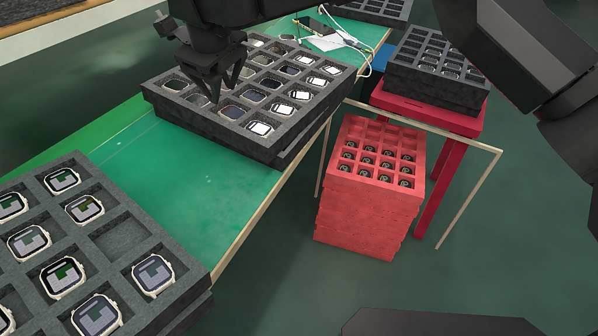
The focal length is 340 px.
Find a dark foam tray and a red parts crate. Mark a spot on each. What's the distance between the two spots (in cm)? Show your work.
Dark foam tray: pixel (417, 46), depth ~ 121.8 cm
Red parts crate: pixel (387, 136), depth ~ 132.9 cm
Difference across the image ~ 32.1 cm
Depth difference = 132.9 - 121.8 = 11.1 cm
Distance = sqrt(difference across the image**2 + depth difference**2) = sqrt(32.1**2 + 11.1**2) = 34.0 cm
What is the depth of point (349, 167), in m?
1.189
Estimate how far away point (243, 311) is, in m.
1.194
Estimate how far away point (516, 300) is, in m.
1.309
